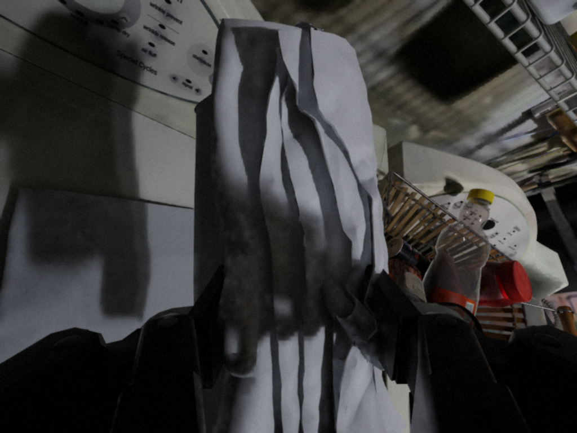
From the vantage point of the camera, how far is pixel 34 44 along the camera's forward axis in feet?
1.00

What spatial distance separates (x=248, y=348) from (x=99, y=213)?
0.27 m

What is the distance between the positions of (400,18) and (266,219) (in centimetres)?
66.6

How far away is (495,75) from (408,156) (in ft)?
1.24

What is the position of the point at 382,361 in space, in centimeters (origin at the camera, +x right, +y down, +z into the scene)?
(2.8, 4.3, 8.8)

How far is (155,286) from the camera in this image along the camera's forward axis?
29.2 centimetres

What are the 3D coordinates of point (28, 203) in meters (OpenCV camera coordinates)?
(-0.221, -0.011, 0.253)

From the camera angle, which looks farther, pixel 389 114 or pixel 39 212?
pixel 389 114

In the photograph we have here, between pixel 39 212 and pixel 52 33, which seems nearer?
pixel 39 212

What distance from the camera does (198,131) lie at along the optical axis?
201mm

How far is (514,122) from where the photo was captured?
81.2cm

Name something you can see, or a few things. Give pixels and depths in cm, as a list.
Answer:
- clear bottle [447,274]: 44.2 cm
- wicker basket [433,212]: 48.1 cm

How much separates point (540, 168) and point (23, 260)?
3.745 ft

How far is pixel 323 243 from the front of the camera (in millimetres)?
106

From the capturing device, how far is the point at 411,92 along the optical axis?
0.74m

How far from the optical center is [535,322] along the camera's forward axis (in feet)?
2.49

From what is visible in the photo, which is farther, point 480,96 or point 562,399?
point 480,96

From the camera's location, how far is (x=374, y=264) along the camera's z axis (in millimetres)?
98
